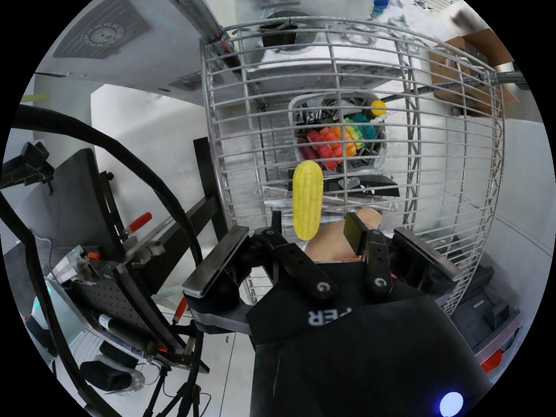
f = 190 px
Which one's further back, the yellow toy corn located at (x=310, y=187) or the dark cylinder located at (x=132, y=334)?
the dark cylinder
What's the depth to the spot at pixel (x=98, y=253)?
20.9 centimetres
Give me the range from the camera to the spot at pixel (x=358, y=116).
53.1 centimetres
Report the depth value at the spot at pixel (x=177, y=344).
31.3 centimetres
